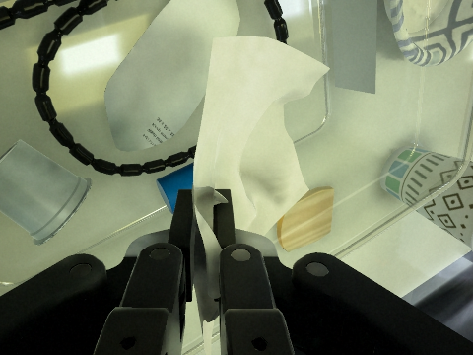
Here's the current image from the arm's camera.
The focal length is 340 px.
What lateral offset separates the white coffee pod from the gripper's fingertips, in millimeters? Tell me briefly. 88 mm left.
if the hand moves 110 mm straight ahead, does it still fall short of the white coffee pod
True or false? False
